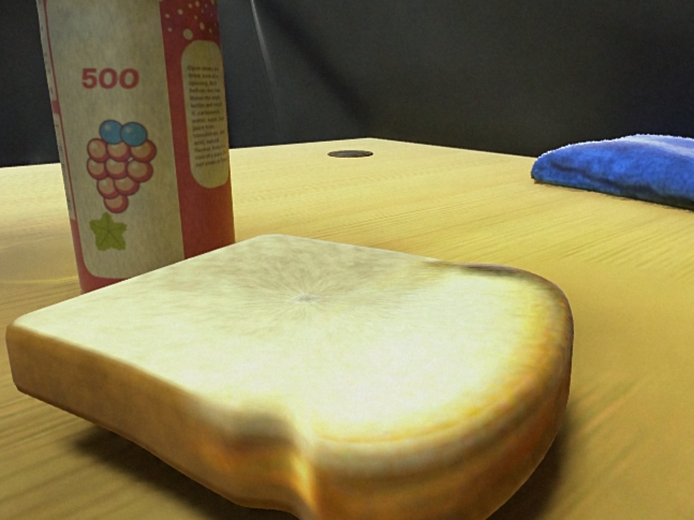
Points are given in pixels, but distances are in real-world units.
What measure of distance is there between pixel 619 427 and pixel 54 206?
0.42 m

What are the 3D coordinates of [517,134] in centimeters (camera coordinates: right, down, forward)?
(22.1, -16.2, 67.4)

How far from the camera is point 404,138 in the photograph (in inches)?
33.23

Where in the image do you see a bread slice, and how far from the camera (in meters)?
(449, 406), 0.094 meters

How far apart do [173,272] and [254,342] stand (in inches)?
2.38

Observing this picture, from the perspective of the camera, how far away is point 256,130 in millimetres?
1040

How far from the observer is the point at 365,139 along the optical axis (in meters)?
0.87

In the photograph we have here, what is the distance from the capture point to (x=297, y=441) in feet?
0.31

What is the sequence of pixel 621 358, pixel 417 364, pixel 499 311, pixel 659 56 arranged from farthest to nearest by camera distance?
pixel 659 56 > pixel 621 358 > pixel 499 311 > pixel 417 364

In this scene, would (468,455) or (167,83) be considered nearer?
(468,455)

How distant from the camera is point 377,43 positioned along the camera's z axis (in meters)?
0.78

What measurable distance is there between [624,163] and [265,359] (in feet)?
1.28

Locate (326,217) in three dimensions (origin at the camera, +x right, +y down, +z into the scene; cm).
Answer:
(-1.3, -3.0, 38.4)

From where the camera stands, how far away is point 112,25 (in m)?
0.20

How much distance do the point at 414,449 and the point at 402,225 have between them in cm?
27.6

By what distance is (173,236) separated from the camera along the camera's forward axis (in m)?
0.23

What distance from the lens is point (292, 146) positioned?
793 millimetres

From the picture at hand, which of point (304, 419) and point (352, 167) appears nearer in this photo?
point (304, 419)
